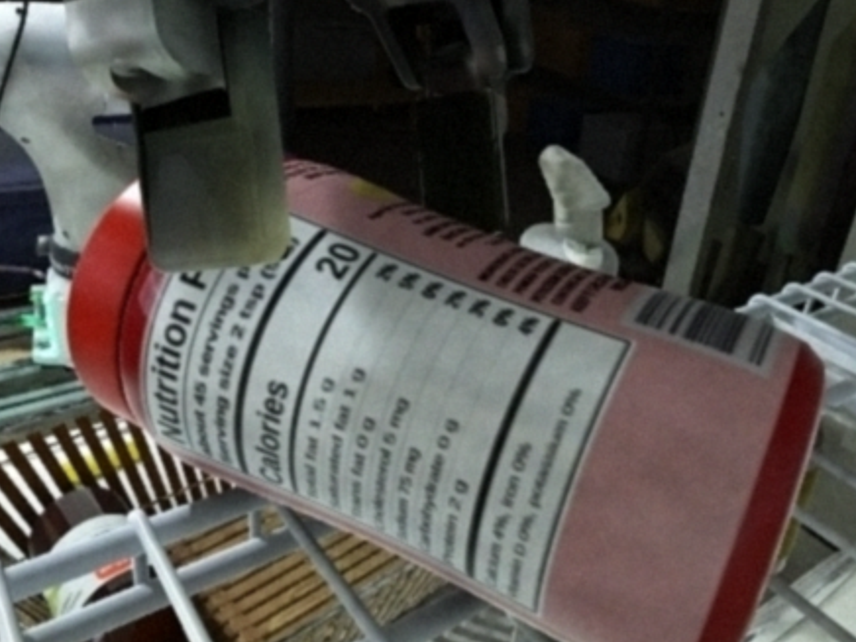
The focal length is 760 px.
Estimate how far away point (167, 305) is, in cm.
13.2
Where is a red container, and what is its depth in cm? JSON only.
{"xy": [572, 432], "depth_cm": 11.1}
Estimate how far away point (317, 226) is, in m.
0.135
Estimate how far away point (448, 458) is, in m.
0.116
